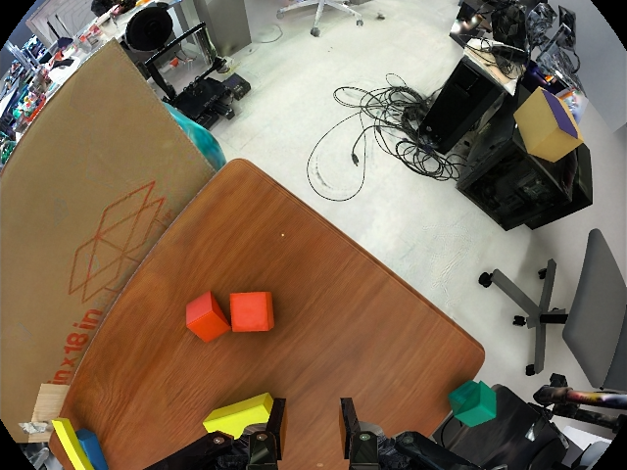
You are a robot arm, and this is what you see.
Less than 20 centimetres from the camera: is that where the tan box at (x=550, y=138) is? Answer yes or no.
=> No
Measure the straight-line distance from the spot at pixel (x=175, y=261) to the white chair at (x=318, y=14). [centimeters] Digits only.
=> 187.8
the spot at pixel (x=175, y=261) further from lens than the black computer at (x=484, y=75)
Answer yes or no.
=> No
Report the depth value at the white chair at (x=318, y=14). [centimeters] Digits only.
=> 125.7
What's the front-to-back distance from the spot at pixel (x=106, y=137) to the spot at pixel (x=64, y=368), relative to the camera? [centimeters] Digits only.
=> 3.7
